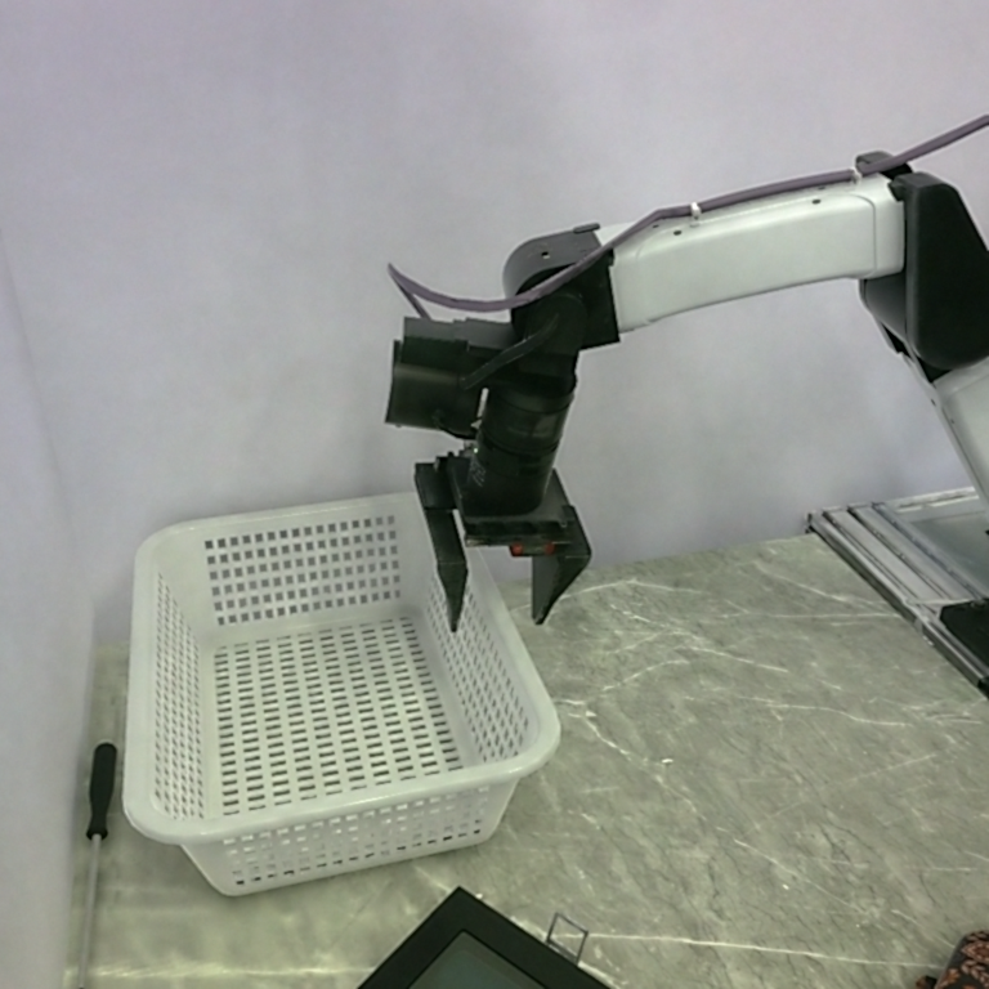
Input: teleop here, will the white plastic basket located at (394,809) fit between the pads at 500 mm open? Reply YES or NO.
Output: YES
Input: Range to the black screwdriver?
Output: 718 mm
